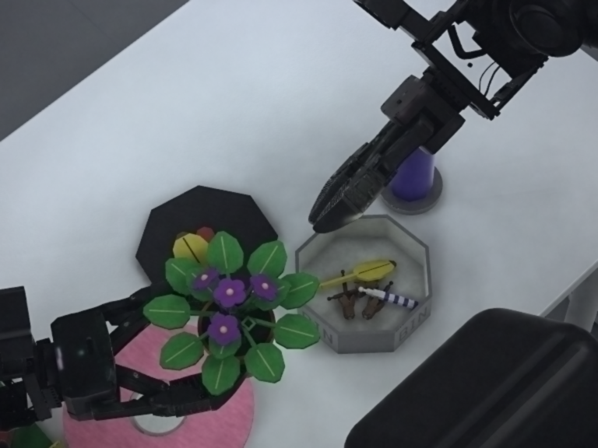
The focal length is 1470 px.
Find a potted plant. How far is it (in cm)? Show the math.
Location: (223, 331)
Edges: (174, 370), (287, 257)
Apparent size = sqrt((287 - 174)^2 + (370 - 257)^2) = 160 px
Physical size ≈ 14.0 cm
Distance from the camera = focal length * physical size / apparent size = 1470 * 14.0 / 160 = 128.6 cm
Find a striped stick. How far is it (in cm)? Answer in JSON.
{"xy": [395, 299], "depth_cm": 160.5}
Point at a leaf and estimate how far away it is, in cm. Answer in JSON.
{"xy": [363, 272], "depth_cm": 162.2}
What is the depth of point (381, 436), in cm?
84.3
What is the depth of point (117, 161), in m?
1.730
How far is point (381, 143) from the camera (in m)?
1.387
